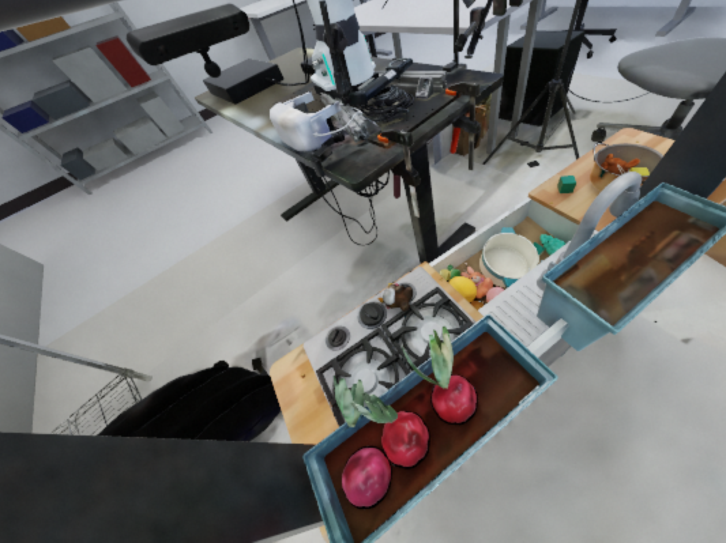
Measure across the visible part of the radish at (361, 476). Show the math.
Real size ≈ 4.8 cm
Edges: (341, 476), (390, 476)
Size in the image = 390 - 341 = 49 px
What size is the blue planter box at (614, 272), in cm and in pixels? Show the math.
Real size ≈ 26.8 cm
Edges: (564, 319), (698, 196)
Size in the image = √((698 - 564)² + (319 - 196)²) = 182 px
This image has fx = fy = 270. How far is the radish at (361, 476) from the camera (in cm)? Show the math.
Distance from the camera = focal length · real size / size in the image = 270 · 4.8 / 49 = 26.4 cm
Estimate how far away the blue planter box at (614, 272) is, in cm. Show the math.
Distance from the camera = focal length · real size / size in the image = 270 · 26.8 / 182 = 39.8 cm
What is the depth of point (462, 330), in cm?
46.5
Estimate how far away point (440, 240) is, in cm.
139.8
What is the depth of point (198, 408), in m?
0.924
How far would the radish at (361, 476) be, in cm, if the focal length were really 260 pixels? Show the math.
Distance from the camera = focal length · real size / size in the image = 260 · 4.8 / 49 = 25.5 cm
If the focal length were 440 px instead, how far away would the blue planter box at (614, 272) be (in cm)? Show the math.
Distance from the camera = focal length · real size / size in the image = 440 · 26.8 / 182 = 64.8 cm
